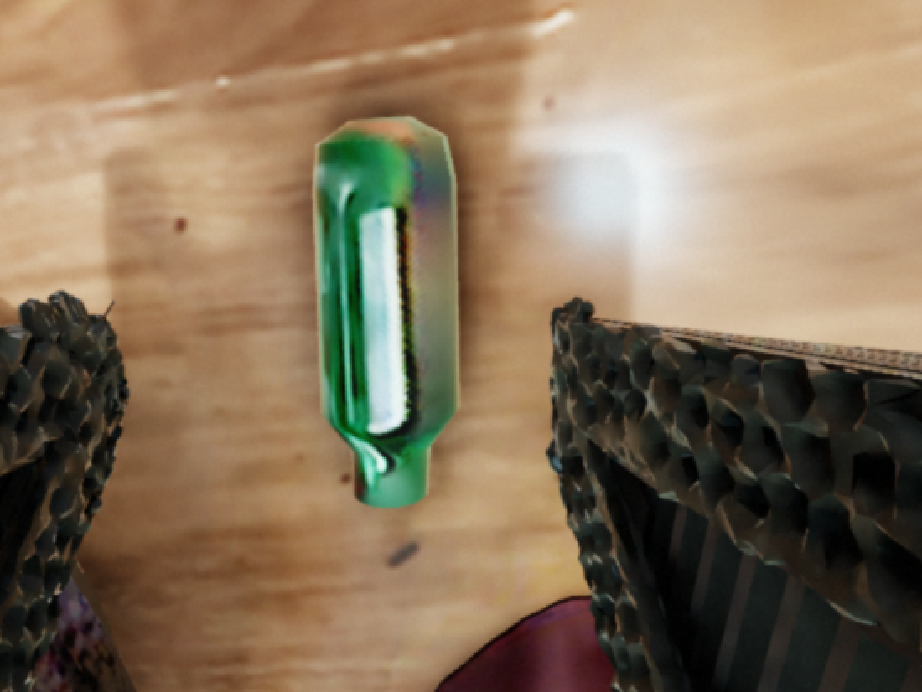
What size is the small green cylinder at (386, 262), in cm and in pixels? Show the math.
Actual size ≈ 7.3 cm
Edge pixels: (381, 117), (395, 507)
Size in the image = √((395 − 381)² + (507 − 117)²) = 390 px
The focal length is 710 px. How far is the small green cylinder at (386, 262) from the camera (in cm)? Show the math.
Depth = focal length × actual size / size in the image = 710 × 7.3 / 390 = 13.3 cm
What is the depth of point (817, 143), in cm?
12.8
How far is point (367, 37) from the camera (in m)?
0.14
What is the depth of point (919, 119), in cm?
12.5
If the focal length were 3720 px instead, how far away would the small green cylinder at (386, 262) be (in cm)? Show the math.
Depth = focal length × actual size / size in the image = 3720 × 7.3 / 390 = 69.6 cm
